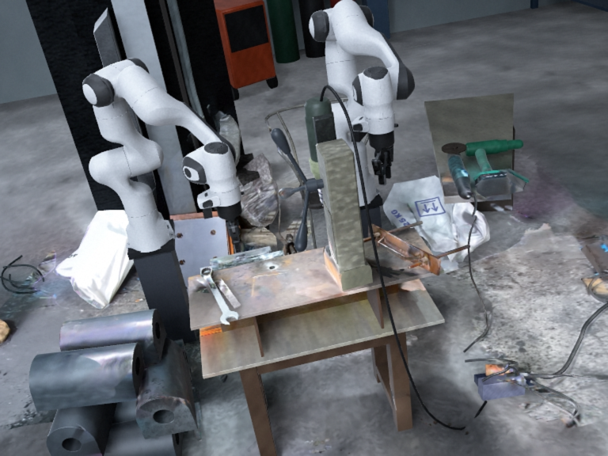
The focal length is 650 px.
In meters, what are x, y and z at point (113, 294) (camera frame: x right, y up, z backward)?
(-0.856, -0.301, -2.905)

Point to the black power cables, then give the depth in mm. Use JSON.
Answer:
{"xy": [569, 360], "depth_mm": 2218}

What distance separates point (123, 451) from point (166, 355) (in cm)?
31.5

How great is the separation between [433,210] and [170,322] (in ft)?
3.989

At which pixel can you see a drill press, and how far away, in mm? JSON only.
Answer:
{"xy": [347, 235], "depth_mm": 1663}

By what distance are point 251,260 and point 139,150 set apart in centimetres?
56.3

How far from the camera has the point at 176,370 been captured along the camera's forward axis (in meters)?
2.071

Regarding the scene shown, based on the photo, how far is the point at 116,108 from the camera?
2095 millimetres

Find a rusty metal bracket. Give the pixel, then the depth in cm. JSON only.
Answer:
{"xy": [428, 263], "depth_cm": 176.2}

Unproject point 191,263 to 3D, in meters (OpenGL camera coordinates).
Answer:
(-0.494, -0.154, -2.828)

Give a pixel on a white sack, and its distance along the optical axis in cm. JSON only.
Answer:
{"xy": [106, 257], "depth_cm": 285.7}

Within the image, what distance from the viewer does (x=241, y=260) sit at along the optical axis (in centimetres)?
204.2

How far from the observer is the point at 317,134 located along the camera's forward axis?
1629 millimetres

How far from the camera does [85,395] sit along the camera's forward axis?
1916 millimetres

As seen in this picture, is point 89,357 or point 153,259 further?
point 153,259

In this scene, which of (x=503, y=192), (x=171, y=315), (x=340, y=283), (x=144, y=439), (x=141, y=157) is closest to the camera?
(x=340, y=283)

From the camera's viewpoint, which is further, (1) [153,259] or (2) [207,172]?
(1) [153,259]

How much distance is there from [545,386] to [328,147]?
113.2cm

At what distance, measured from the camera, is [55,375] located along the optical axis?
1.891 m

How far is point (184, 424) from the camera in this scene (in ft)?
6.508

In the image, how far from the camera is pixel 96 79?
6.371 feet
